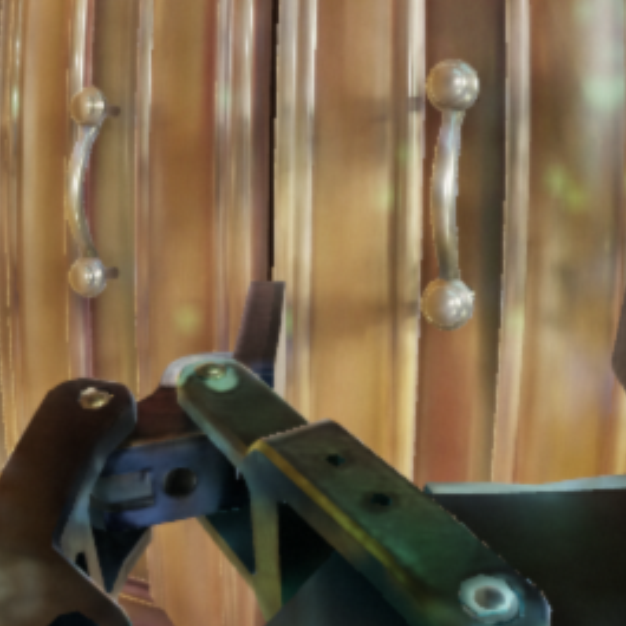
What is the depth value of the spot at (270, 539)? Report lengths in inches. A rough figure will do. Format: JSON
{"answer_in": 4}
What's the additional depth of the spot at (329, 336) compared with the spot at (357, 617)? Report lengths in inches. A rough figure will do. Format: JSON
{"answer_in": 9}
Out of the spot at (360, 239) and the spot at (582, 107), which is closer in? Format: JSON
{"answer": "spot at (582, 107)"}
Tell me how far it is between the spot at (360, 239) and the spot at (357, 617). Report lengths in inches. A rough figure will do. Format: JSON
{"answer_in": 9}
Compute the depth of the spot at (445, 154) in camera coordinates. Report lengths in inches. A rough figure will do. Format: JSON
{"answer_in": 10}
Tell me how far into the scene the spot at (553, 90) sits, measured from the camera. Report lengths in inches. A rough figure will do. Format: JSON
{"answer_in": 10}
